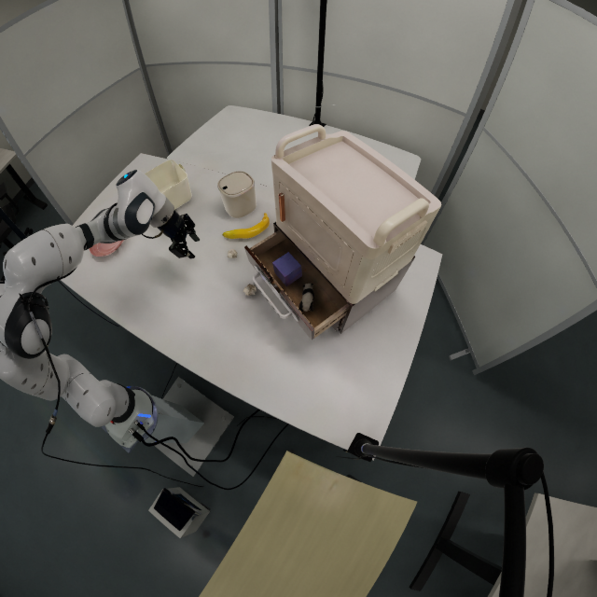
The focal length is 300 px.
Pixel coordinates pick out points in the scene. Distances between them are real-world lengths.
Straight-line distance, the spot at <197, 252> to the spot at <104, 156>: 131 cm.
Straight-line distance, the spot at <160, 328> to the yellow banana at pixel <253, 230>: 48 cm.
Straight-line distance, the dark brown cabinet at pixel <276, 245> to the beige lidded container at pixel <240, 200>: 27 cm.
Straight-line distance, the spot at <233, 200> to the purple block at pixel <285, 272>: 42 cm.
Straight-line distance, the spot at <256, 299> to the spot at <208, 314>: 17 cm.
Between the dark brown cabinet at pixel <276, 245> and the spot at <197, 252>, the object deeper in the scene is the spot at <197, 252>.
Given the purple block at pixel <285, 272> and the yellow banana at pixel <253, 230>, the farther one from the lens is the yellow banana.
